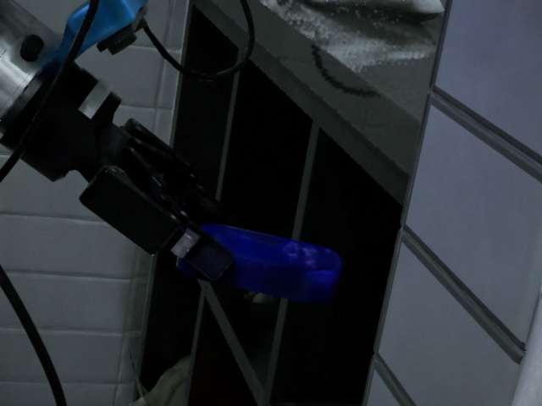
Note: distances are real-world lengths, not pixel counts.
**The spot at <174, 324> and the spot at <506, 315>: distance?**
1.00 meters

**Depth-wise, which is further back, the spot at <522, 32> or the spot at <190, 83>?**
the spot at <190, 83>

**From where the camera stands, is the spot at <506, 315> or the spot at <174, 324> closer?**
the spot at <506, 315>

**is the spot at <528, 180> further away than 0.96 meters from cam**
no

